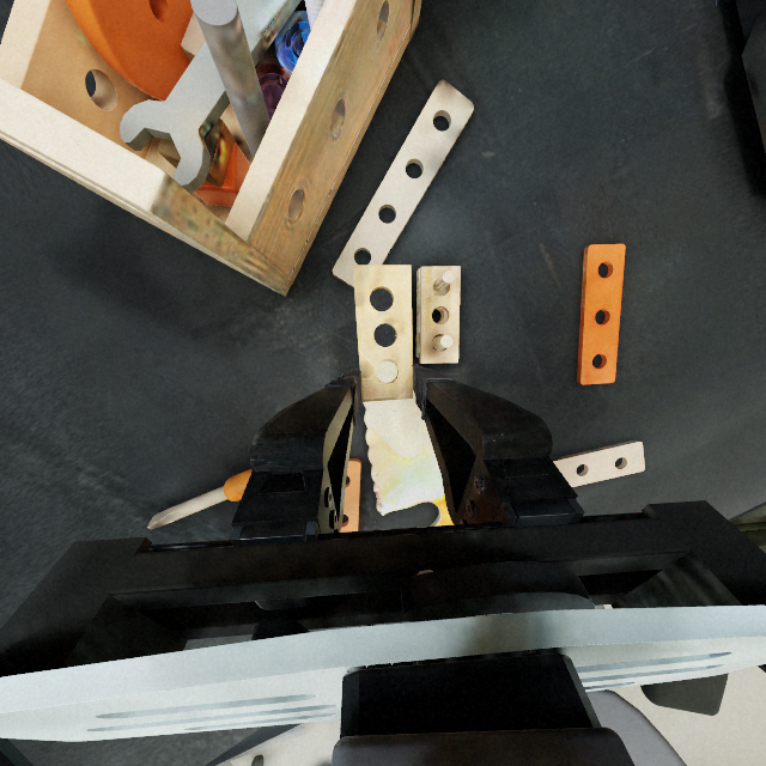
Measured against the claw, the orange flat strip at (593, 341) lies right.
Right now, the grey toy wrench at (204, 104) is 6.5 inches from the gripper tips.
The lateral move that lines the hand up with the flat wooden strip at (372, 232) is 0.1 inches to the left.
